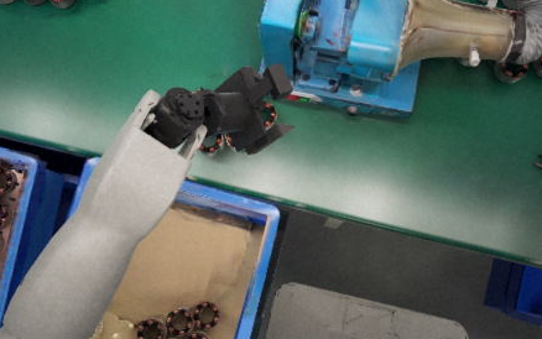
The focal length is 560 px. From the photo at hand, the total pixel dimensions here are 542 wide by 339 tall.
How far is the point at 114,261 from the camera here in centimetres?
66.0

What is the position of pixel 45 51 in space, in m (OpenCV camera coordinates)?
(-0.427, -0.224, 1.041)

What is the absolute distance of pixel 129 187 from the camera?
2.174 feet

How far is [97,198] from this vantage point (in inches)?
25.57

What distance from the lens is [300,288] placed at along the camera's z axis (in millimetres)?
1438

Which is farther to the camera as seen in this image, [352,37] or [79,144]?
[79,144]

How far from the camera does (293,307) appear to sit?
143.0 centimetres

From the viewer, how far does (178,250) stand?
1.069m

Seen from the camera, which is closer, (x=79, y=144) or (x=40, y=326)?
(x=40, y=326)

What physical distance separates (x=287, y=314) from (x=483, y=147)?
0.687 metres

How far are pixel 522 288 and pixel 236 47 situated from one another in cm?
97.2

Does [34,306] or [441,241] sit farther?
[441,241]

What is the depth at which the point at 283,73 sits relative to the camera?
0.756 metres

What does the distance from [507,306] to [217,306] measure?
0.829 m

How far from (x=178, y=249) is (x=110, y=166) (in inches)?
17.45

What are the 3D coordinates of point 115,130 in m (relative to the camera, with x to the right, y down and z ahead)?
(-0.283, -0.071, 1.007)

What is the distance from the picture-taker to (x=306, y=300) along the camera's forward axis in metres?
1.433
